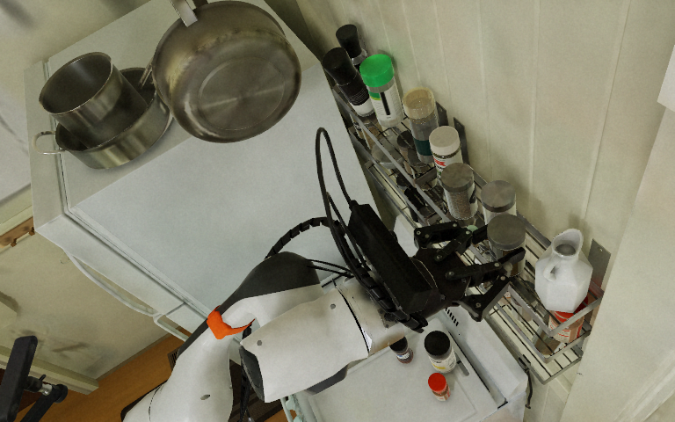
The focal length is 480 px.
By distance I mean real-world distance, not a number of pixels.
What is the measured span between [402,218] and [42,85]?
114.6 cm

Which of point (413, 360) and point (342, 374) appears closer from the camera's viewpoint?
point (342, 374)

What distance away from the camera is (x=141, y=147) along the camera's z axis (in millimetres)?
1050

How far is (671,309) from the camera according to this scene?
17.65 inches

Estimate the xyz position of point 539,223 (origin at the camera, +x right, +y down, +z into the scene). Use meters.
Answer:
(0.279, 0.018, 0.658)

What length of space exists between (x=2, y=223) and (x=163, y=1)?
1106 mm

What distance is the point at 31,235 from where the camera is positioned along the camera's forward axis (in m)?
1.877

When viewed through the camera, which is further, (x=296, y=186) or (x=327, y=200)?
(x=296, y=186)

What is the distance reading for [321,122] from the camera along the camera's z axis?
1.201 metres

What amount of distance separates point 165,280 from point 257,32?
0.831m

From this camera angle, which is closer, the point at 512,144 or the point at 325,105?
the point at 512,144

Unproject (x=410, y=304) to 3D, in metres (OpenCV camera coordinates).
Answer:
(0.072, 0.092, 0.466)

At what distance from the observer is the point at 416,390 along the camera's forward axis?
1287mm

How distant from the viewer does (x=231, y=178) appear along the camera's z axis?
1.191 meters

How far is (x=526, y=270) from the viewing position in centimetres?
79.1

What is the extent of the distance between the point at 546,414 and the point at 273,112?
3.962ft

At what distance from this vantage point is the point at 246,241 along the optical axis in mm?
1373
